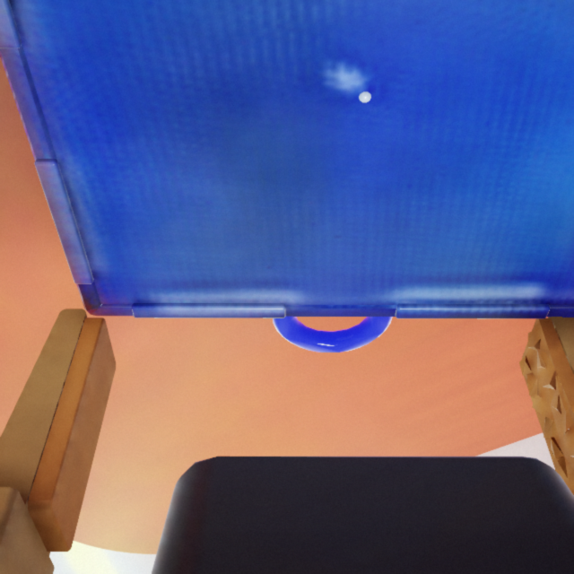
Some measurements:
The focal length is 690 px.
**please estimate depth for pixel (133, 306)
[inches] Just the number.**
3.8

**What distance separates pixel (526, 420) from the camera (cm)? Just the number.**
21.0

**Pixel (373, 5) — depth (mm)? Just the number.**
66

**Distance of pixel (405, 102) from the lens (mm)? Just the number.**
74

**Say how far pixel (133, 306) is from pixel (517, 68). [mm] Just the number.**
59

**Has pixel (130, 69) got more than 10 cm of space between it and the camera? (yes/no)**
No

